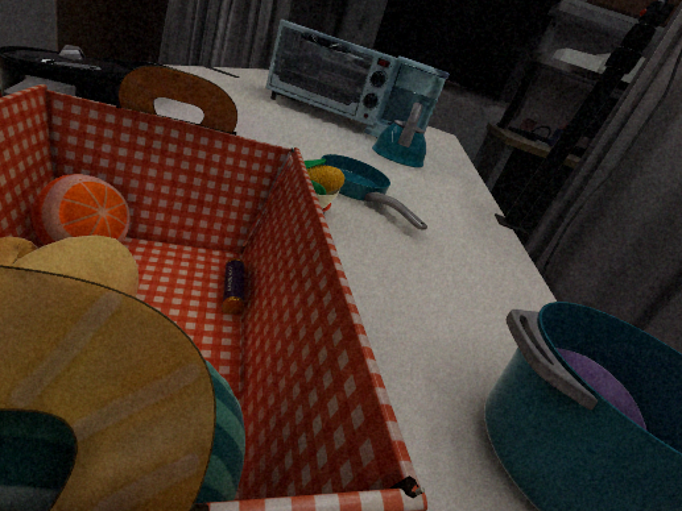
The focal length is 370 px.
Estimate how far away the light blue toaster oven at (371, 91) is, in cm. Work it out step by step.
Actual size ~ 45.8 cm
Opposite edges: (271, 60), (432, 110)
Apparent size = sqrt((432 - 271)**2 + (110 - 60)**2) = 169 px
Distance = focal length * actual size / apparent size = 370 * 45.8 / 169 = 100.3 cm
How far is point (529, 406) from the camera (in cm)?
19.6
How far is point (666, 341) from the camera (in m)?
0.870
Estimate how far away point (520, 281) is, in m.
0.456
